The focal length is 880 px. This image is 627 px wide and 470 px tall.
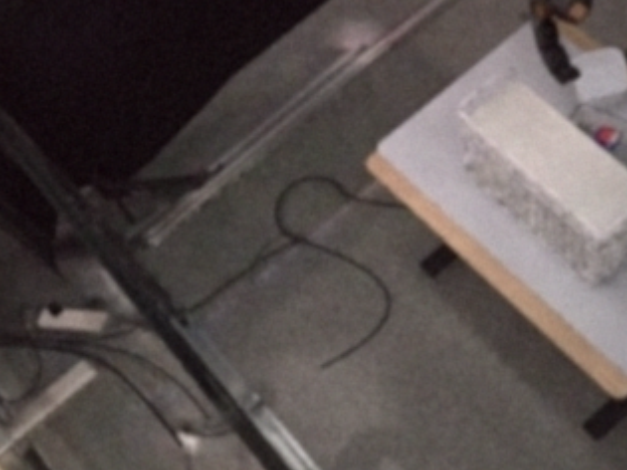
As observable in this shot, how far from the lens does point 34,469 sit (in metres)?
2.578

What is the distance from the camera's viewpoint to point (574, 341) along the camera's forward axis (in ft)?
5.771

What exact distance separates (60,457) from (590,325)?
162.4 centimetres

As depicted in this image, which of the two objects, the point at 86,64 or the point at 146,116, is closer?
the point at 86,64

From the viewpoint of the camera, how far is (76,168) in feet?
9.445

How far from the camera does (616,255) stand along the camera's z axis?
5.873ft

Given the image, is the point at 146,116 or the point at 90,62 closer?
the point at 90,62

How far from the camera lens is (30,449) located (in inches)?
102.75

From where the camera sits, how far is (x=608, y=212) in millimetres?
1636

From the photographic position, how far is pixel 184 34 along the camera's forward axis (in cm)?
276.0

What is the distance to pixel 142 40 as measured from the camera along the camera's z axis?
2624 millimetres

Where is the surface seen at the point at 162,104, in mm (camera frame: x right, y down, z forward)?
(-475, -407, 2862)

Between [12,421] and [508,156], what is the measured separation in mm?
1699

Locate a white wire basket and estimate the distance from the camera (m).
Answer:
(522,136), 1.749 m

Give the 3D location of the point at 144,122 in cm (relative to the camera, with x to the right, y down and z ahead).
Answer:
(-52.6, -34.6, 282.9)

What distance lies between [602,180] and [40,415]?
5.818 ft

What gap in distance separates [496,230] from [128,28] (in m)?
1.276
